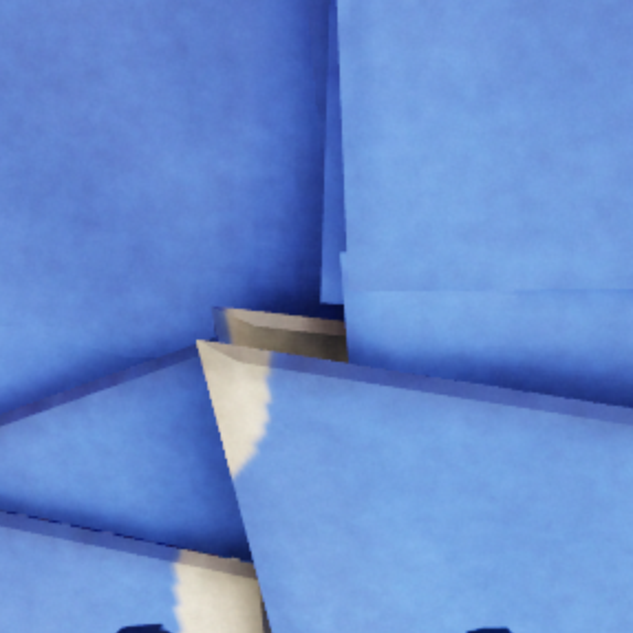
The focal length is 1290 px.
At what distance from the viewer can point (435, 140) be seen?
0.157m

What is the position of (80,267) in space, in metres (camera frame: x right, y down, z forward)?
(-0.035, -0.007, 0.192)

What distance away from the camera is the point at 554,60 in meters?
0.152

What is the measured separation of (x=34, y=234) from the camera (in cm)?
19.2

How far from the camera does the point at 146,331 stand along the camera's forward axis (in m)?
0.194

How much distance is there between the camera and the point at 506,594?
0.178 meters

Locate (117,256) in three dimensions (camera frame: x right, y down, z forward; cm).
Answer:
(-2.9, -0.9, 19.0)

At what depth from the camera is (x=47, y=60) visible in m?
0.181

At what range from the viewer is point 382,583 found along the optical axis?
0.182m

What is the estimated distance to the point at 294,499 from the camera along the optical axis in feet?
0.584

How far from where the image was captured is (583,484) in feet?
0.546

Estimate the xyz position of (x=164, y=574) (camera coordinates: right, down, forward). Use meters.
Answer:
(-0.024, 0.040, 0.204)
